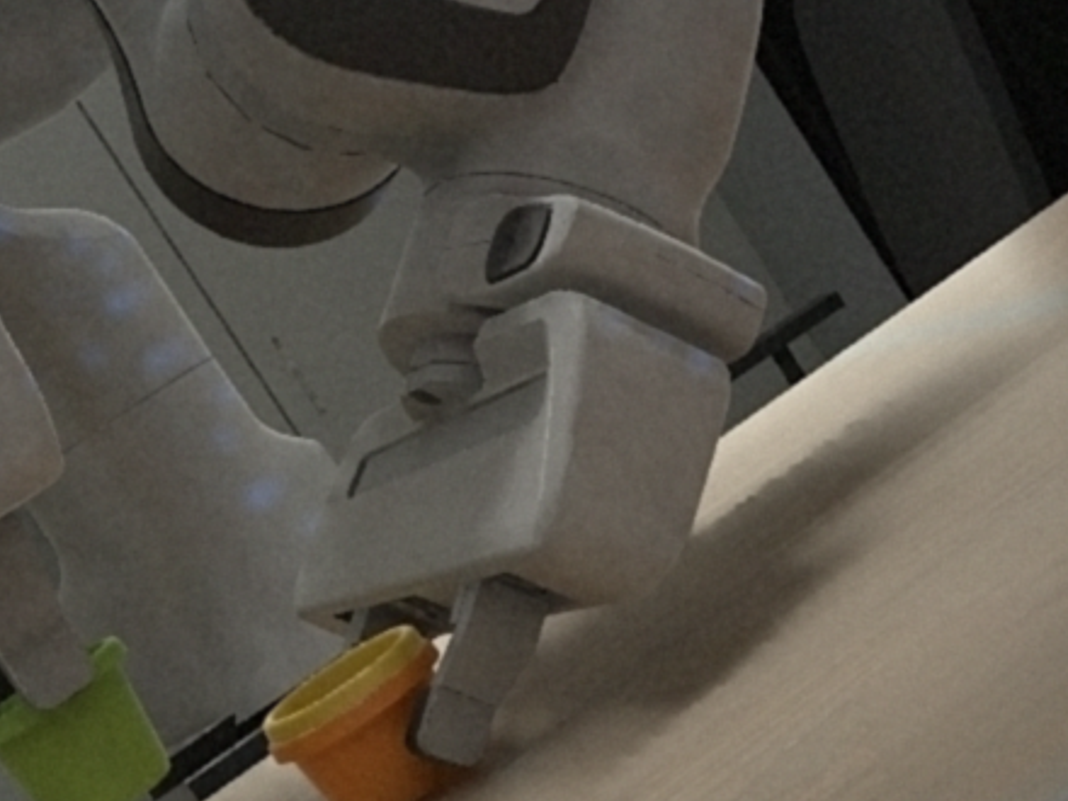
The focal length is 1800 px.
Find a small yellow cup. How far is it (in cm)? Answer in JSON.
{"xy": [375, 654], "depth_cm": 53.2}
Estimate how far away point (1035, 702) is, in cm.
31.0
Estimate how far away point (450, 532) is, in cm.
49.2
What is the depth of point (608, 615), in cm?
56.7
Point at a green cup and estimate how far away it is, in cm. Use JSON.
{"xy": [78, 765], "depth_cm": 46.3}
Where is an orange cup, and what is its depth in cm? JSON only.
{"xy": [341, 763], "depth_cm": 49.5}
